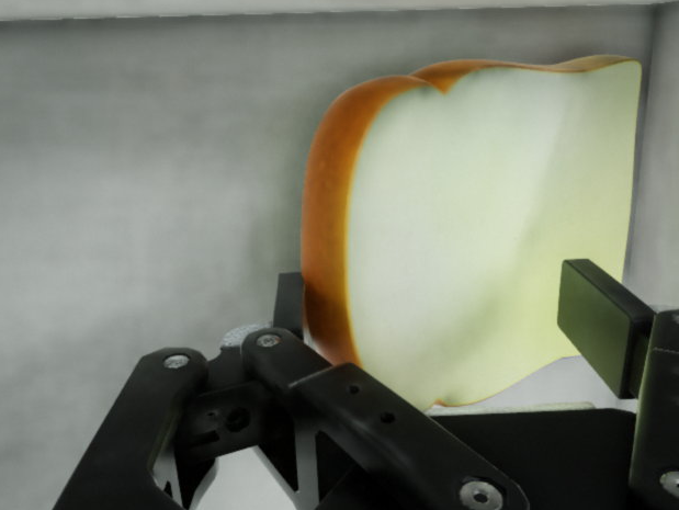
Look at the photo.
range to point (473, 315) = 17.4 cm
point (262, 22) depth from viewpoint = 16.3 cm
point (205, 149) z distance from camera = 16.7 cm
